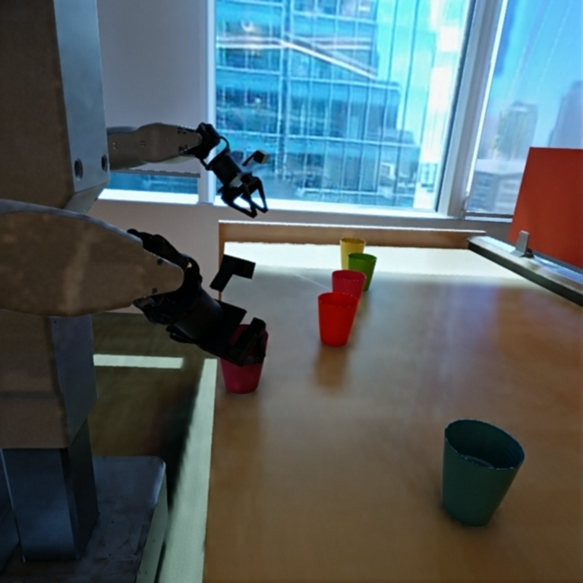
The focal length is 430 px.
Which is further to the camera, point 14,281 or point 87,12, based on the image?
point 87,12

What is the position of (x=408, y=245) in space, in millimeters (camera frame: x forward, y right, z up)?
(1653, 449, 177)

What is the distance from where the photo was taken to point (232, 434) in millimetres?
559

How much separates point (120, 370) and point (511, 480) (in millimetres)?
1950

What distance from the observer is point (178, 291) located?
0.528m

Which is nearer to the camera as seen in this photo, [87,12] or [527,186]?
[87,12]

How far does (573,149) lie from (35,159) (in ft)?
4.353

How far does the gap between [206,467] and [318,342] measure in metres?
0.921

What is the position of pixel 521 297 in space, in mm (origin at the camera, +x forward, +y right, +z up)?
(1150, 616, -17)

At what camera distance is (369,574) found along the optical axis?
391 millimetres

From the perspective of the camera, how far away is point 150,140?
3.333 feet

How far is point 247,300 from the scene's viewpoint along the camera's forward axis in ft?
3.307

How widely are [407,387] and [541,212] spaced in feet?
3.146

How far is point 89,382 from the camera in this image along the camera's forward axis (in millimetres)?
883

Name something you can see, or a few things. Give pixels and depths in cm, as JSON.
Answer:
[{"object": "red cup", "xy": [332, 324], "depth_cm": 78.6}]

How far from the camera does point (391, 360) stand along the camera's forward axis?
0.774 m

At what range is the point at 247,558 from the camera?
1.308 feet

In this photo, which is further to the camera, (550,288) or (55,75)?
(550,288)
